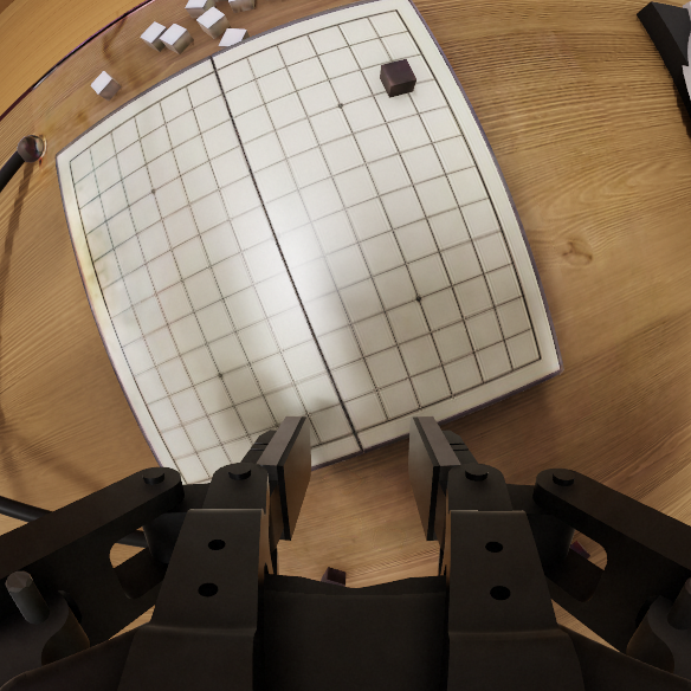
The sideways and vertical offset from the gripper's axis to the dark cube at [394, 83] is 1.3 cm to the right and 12.9 cm up.
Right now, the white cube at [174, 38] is 20.4 cm from the gripper tips.
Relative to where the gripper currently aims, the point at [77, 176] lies 13.5 cm to the left and 10.9 cm up.
